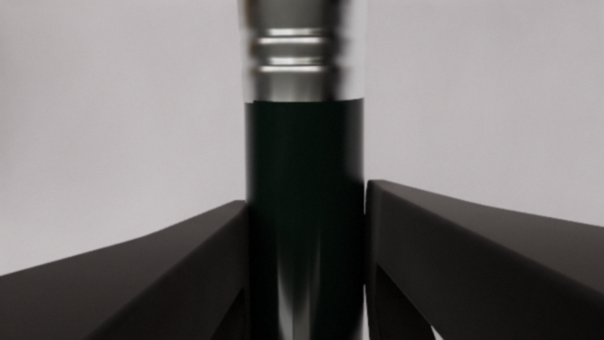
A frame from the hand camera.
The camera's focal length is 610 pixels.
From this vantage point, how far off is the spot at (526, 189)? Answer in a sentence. Measured from the camera, the spot at (526, 189) is 15.8 cm away.
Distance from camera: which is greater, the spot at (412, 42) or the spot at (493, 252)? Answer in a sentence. Of the pair the spot at (412, 42) and the spot at (493, 252), the one farther out is the spot at (412, 42).
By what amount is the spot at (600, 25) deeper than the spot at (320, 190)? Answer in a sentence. Compared with the spot at (320, 190), the spot at (600, 25) is farther from the lens by 7.9 cm.
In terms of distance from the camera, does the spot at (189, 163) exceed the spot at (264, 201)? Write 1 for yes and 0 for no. 1
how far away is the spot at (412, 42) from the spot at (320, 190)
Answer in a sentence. The actual distance between the spot at (320, 190) and the spot at (412, 42) is close to 10.6 cm.
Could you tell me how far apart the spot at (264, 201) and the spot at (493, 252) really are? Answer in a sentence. distance from the spot at (264, 201) to the spot at (493, 252) is roughly 4.6 cm
